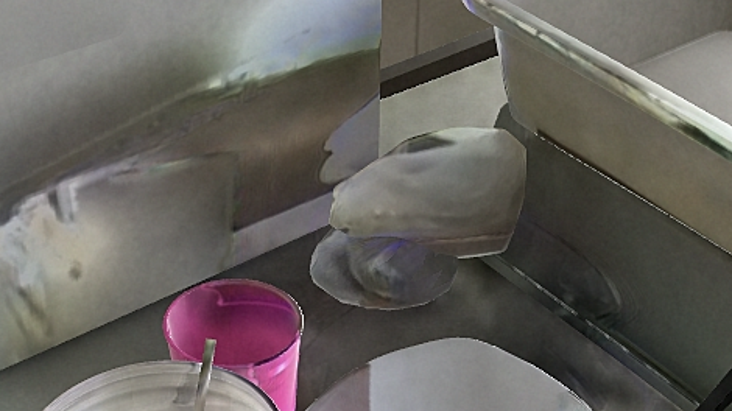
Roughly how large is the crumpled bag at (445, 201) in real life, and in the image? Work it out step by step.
True size ≈ 18.7 cm
Endpoints: (318, 286), (526, 149)
Apparent size = √((526 − 318)² + (286 − 149)²) = 249 px
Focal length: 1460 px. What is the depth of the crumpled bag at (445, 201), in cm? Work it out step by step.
Depth = focal length × true size / apparent size = 1460 × 18.7 / 249 = 109.6 cm
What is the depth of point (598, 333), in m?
1.124
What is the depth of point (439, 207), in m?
1.078
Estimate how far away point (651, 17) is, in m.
1.225
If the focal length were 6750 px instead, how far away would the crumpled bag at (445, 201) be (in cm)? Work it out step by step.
Depth = focal length × true size / apparent size = 6750 × 18.7 / 249 = 506.9 cm
